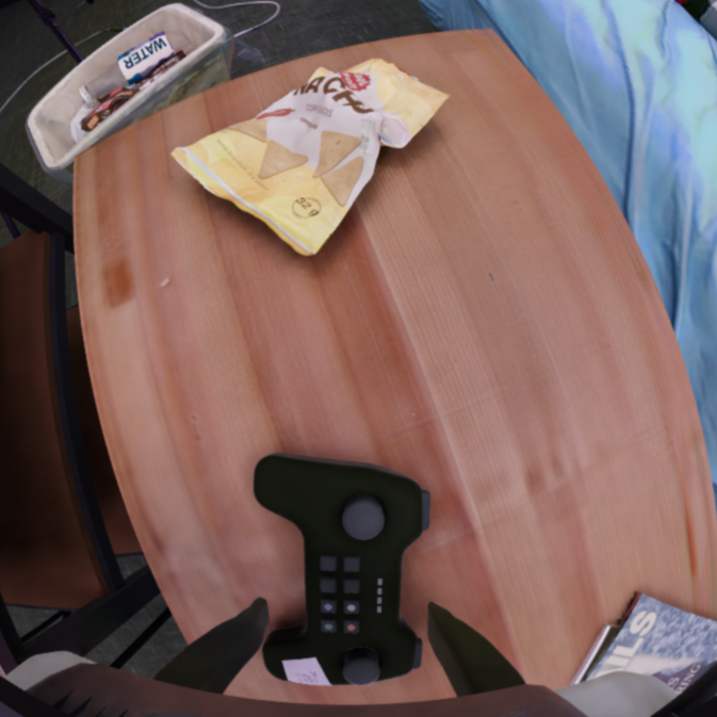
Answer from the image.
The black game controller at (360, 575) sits 19.5 cm from the camera.
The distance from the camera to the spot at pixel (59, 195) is 79.0 cm.
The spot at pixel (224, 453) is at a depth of 24.3 cm.
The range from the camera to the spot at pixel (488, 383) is 24.7 cm.
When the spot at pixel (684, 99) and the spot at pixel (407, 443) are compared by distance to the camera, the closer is the spot at pixel (407, 443).
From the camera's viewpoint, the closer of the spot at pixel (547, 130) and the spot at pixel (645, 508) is the spot at pixel (645, 508).
